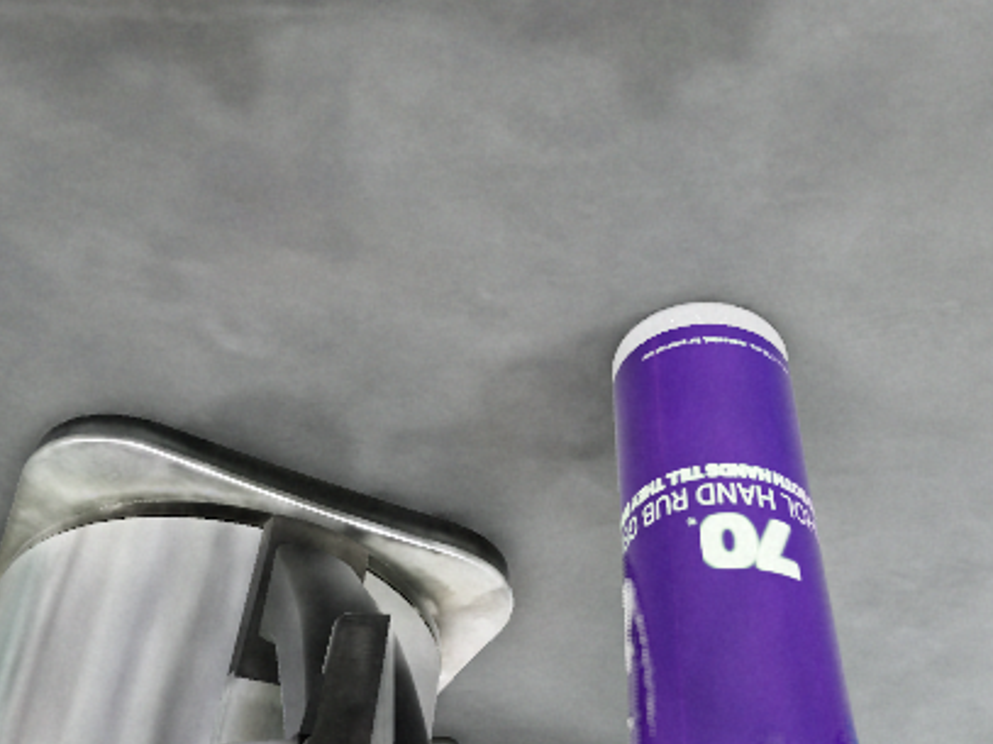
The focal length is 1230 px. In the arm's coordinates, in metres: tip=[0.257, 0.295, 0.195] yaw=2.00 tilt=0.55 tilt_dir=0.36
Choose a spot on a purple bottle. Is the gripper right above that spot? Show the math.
Purple bottle: at (735, 567)
Where the gripper would land: (652, 28)
Gap right in the picture: about 0.022 m
Gap up in the picture: about -0.078 m
Picture right, in the arm's axes = (cos(yaw), sin(yaw)) = (cos(2.00), sin(2.00)) = (-0.416, 0.909)
Picture up, in the arm's axes = (-sin(yaw), cos(yaw)) = (-0.909, -0.416)
Move = gap right * picture right + gap up * picture up = 0.022 * (-0.416, 0.909) + (-0.078) * (-0.909, -0.416) = (0.062, 0.052) m
Target = tip + move = (0.257, 0.295) + (0.062, 0.052) = (0.319, 0.347) m
Length of the move = sqrt(0.062^2 + 0.052^2) = 0.081 m
Lined up (within 0.02 m)? 0.081 >= 0.02, so no
